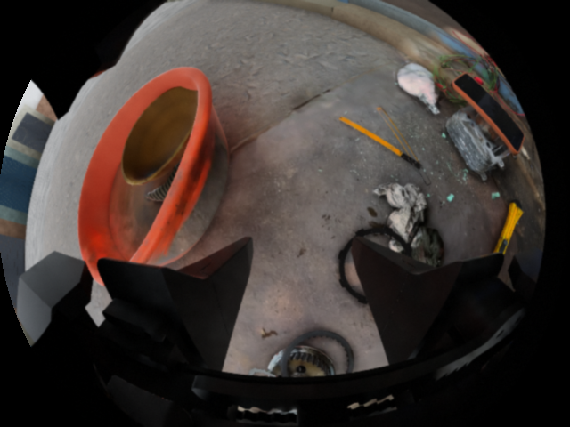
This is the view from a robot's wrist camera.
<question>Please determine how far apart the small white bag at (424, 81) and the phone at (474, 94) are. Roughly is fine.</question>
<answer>Approximately 14 centimetres.</answer>
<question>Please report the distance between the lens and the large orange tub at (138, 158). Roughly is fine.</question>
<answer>Around 37 centimetres.</answer>
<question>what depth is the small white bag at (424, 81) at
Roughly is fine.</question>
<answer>Its depth is about 29 centimetres.</answer>
